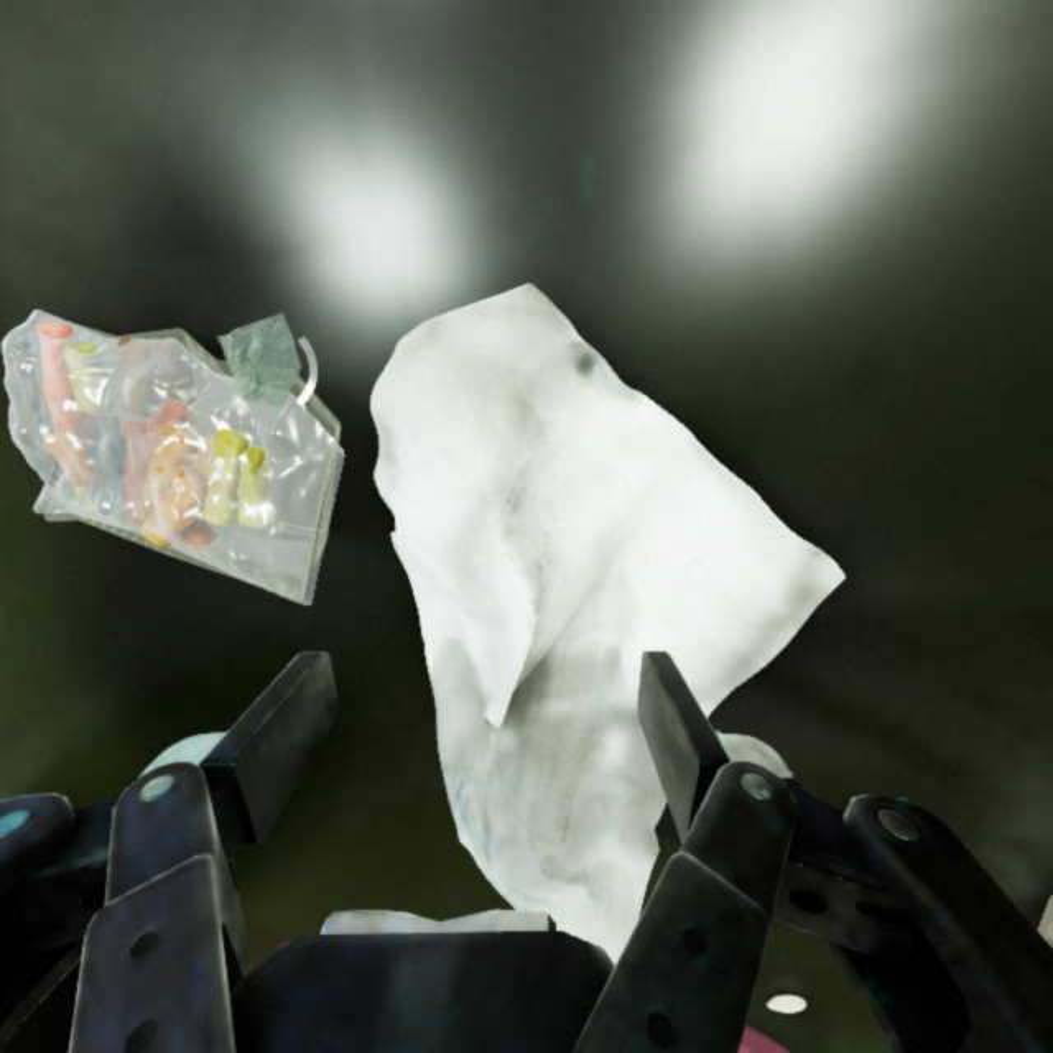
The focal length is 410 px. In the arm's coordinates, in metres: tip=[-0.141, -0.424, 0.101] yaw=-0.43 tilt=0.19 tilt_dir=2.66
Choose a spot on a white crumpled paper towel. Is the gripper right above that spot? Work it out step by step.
White crumpled paper towel: at (542, 663)
Going straight down, the gripper lands at: (514, 598)
Offset right in the image ≈ 0.015 m
Offset up in the image ≈ -0.009 m
Image right, in the arm's axes = (cos(yaw), sin(yaw)) = (cos(-0.43), sin(-0.43)) = (0.909, -0.417)
Image up, in the arm's axes = (-sin(yaw), cos(yaw)) = (0.417, 0.909)
Move = offset right × image right + offset up × image up = 0.015 × (0.909, -0.417) + (-0.009) × (0.417, 0.909) = (0.010, -0.014) m
Target = tip + move = (-0.141, -0.424) + (0.010, -0.014) = (-0.131, -0.438) m
Distance to move = √(0.010² + (-0.014)²) = 0.017 m
Lined up (within 0.02 m)? 0.017 < 0.02, so yes
